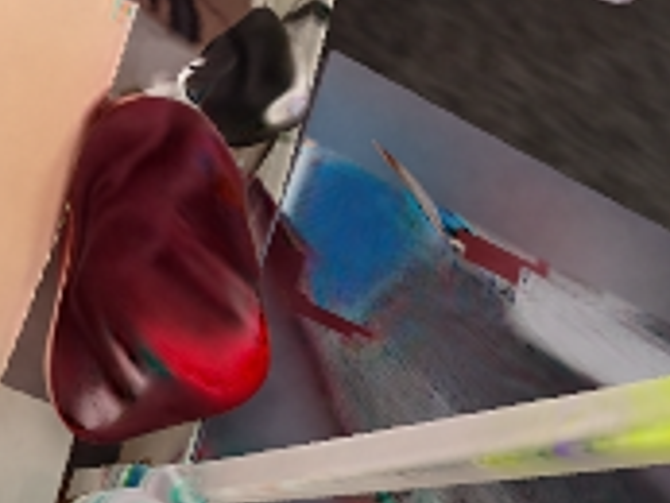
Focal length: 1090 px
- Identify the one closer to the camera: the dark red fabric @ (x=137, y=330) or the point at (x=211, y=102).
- the dark red fabric @ (x=137, y=330)
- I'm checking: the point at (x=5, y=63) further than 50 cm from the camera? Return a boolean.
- true
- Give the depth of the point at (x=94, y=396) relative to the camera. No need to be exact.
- 110 cm
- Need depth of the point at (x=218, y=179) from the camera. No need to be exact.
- 118 cm
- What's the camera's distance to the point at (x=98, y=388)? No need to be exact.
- 110 cm
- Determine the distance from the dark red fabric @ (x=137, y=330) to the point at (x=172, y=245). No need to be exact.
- 10 cm
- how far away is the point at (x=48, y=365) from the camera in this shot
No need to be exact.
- 109 cm
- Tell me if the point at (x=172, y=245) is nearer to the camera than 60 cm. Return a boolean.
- false
